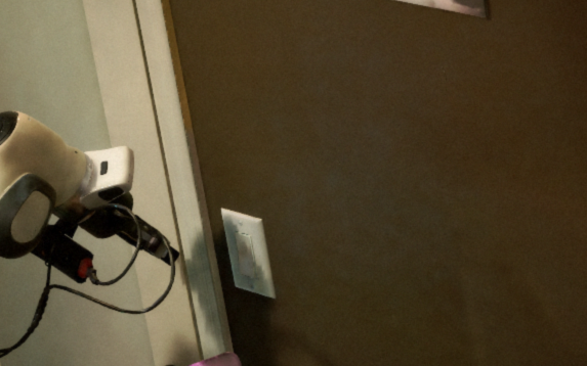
Prompt: What's the range from the camera to the light switch @ x=244, y=265?
A. 6.4 meters
B. 3.5 meters
Response: B

Prompt: Do you think the surface at x=586, y=344 or the surface at x=141, y=334 is closer to the camera?
A. the surface at x=141, y=334
B. the surface at x=586, y=344
Response: B

Prompt: How much distance separates the camera from the surface at x=435, y=252?
A. 17.5 meters
B. 9.9 meters
C. 5.6 meters
D. 3.2 meters
Response: D

